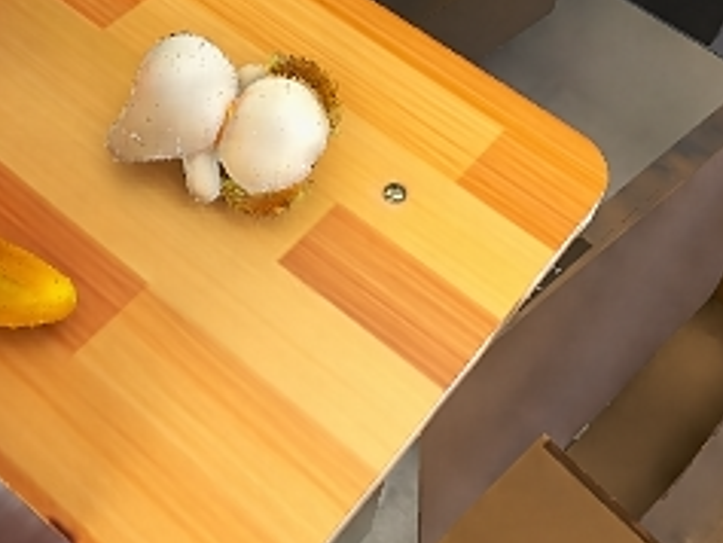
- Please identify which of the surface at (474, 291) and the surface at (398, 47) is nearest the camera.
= surface at (474, 291)
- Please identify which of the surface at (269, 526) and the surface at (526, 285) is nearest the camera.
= surface at (269, 526)
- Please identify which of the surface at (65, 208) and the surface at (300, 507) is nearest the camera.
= surface at (300, 507)
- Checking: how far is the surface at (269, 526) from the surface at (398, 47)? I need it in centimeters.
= 17.2
